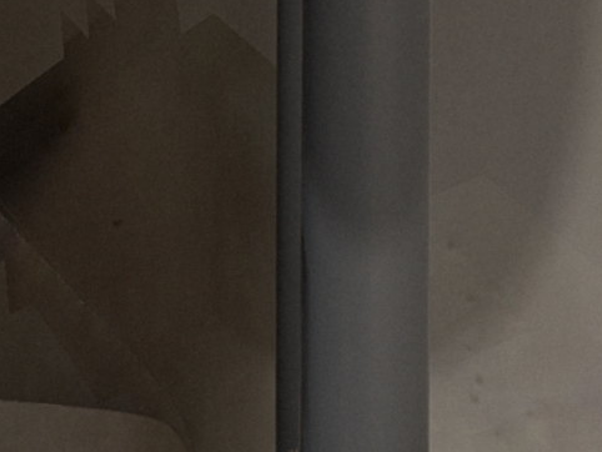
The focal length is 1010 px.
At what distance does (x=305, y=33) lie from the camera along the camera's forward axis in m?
0.181

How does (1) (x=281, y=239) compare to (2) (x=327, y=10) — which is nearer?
(2) (x=327, y=10)

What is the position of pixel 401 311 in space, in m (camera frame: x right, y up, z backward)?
(0.018, -0.015, -0.176)

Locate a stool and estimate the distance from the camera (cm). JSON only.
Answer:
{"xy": [357, 106], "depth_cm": 17.3}

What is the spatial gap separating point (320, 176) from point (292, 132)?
233 mm

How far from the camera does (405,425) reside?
0.177 m

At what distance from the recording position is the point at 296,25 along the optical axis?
0.418 m

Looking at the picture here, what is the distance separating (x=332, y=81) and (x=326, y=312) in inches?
1.59

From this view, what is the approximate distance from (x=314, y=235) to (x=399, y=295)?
0.018 metres

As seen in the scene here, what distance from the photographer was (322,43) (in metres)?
0.176

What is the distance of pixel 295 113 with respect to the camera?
410mm

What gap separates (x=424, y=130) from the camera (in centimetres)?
17.9

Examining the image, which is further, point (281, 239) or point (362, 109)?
point (281, 239)

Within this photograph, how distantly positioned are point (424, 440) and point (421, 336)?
0.061 feet

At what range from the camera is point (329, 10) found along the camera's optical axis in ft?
0.573

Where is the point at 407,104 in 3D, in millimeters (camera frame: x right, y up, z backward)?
(19, 21, -175)

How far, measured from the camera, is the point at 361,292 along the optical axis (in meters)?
0.175
